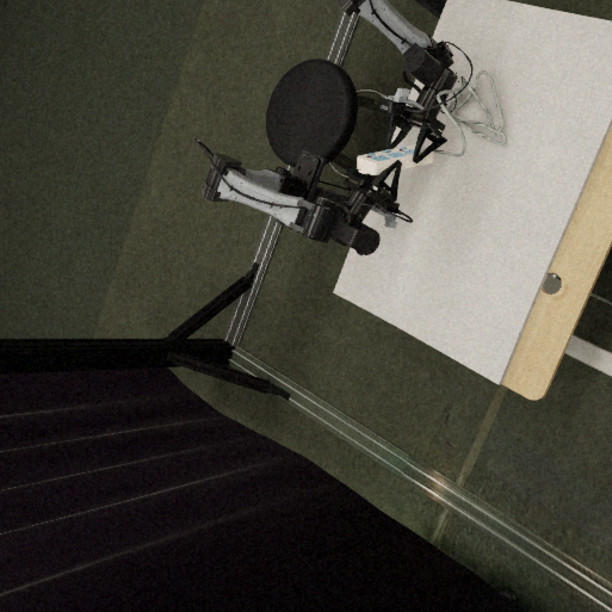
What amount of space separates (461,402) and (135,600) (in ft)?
3.710

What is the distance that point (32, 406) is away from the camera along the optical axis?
8.547 feet

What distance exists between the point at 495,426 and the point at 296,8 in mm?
1778

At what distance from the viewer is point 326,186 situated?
272.3 centimetres

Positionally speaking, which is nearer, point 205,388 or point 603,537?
point 603,537

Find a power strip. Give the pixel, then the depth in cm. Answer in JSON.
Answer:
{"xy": [368, 161], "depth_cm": 151.3}

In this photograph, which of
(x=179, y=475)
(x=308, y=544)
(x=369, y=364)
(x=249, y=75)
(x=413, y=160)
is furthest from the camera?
(x=249, y=75)

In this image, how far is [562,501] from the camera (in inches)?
83.72

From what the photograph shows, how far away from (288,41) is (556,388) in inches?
66.97

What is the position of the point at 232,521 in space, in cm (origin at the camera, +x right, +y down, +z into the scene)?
(-20.7, 61.0, 212.9)

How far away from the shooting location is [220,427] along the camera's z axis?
2.799 metres

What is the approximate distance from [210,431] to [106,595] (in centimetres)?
105.8

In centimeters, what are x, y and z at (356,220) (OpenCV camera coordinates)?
(10.7, -18.3, 154.1)

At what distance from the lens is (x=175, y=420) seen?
2798 millimetres

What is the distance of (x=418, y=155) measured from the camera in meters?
1.530

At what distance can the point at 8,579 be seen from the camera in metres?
1.716

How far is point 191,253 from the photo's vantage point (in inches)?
124.91

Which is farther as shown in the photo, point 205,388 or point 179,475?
point 205,388
